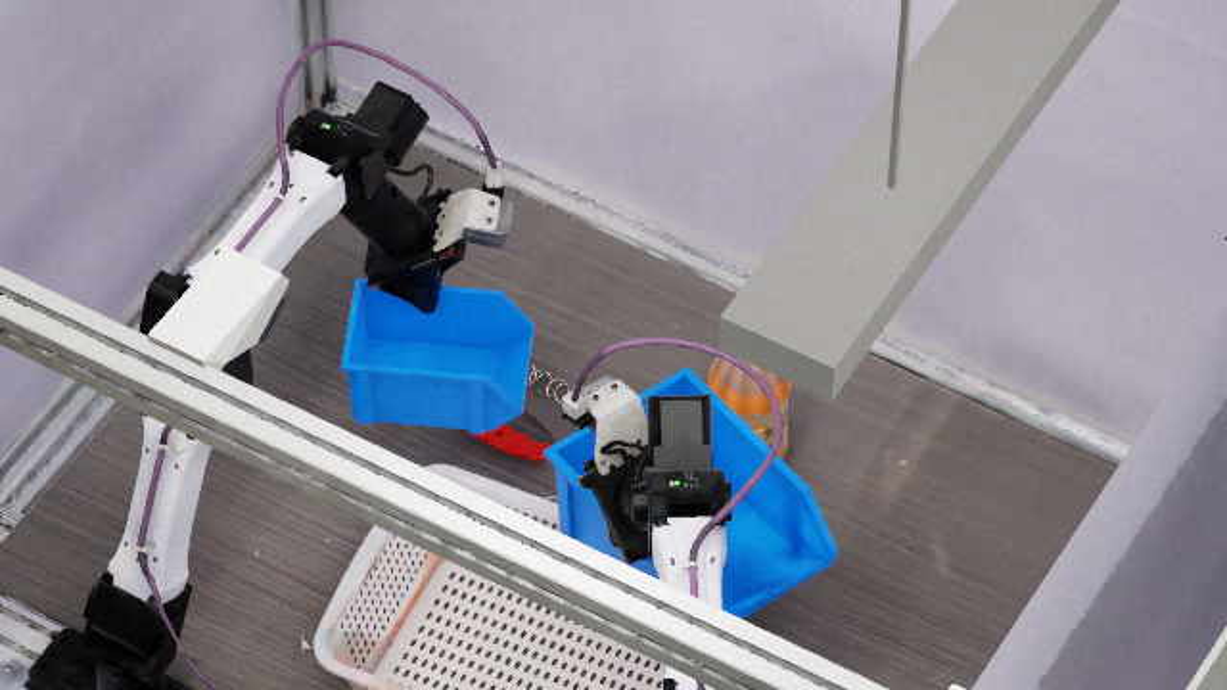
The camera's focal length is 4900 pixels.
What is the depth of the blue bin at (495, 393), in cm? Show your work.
Physical size: about 18.7 cm
Opposite edges: (343, 349), (528, 365)
Size in pixels = sqrt((528 - 343)^2 + (365 - 349)^2) = 186 px
Distance = focal length * physical size / size in pixels = 4900 * 18.7 / 186 = 492.6 cm
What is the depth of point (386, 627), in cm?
468.5
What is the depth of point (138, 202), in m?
4.966
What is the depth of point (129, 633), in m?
4.546
